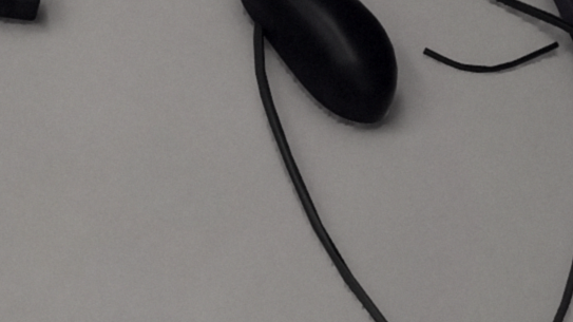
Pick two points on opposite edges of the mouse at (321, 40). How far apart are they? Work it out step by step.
Actual span ≈ 5.4 cm
Opposite edges: (288, 68), (364, 5)
Span in the image = √((364 − 288)² + (68 − 5)²) = 99 px
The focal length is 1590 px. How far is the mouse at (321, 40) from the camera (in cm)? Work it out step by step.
Distance = focal length × actual span / span in the image = 1590 × 5.4 / 99 = 86.7 cm
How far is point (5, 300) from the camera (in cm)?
75.1
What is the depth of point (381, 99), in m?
0.87
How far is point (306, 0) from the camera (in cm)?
87.2
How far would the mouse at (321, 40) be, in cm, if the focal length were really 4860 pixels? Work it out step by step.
Distance = focal length × actual span / span in the image = 4860 × 5.4 / 99 = 265.1 cm
